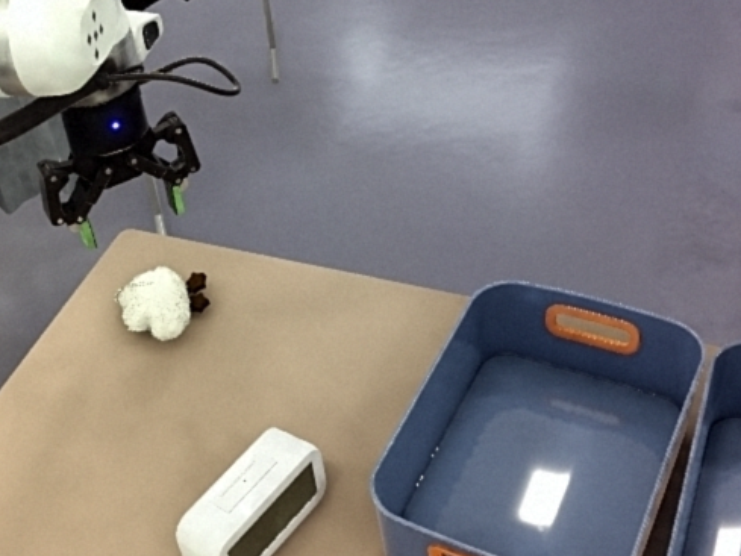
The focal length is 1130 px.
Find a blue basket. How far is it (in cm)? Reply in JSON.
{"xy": [511, 412], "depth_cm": 101.0}
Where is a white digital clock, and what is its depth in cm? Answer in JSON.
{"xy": [264, 487], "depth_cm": 92.1}
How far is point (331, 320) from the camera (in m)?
1.148
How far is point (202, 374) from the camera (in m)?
1.121
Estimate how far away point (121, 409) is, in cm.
110.3
